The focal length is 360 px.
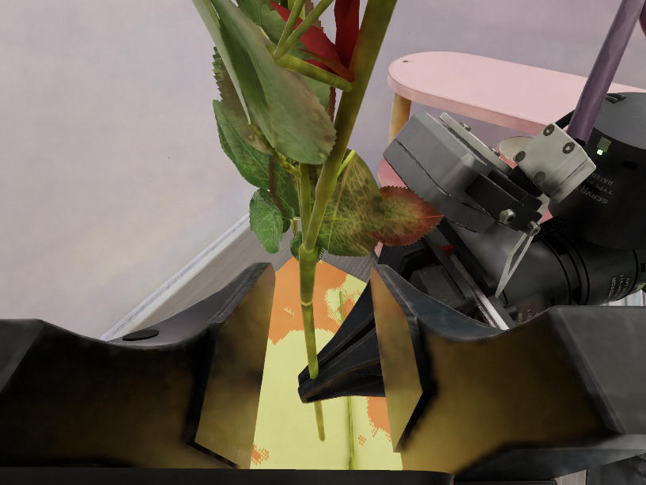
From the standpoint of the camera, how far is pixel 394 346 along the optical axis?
0.342ft

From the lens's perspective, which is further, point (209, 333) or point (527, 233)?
point (527, 233)

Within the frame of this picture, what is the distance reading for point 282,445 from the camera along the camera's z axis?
0.494 metres

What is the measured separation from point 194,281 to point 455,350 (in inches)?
27.98

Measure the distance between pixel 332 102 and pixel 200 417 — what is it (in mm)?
80

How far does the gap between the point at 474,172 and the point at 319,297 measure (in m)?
0.571

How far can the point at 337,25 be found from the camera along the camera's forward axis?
0.062 m

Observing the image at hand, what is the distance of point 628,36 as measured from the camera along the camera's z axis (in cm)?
11.2

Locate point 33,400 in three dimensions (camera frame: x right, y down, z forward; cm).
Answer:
(-2.8, 1.5, 3.5)

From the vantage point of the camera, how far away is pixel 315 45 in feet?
0.212

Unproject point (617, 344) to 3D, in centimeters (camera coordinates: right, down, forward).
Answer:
(2.8, 1.0, 3.3)

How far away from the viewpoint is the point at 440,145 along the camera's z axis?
0.127 metres

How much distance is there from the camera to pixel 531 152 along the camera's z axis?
0.371ft

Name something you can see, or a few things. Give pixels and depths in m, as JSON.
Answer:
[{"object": "pale pink rose stem", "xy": [346, 216], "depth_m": 0.114}]

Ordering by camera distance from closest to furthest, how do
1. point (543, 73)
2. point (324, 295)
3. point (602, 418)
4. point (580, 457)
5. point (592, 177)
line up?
point (602, 418) < point (580, 457) < point (592, 177) < point (543, 73) < point (324, 295)

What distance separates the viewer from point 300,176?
4.31 inches

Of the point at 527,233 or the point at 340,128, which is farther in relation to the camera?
the point at 527,233

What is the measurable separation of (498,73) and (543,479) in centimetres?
56.3
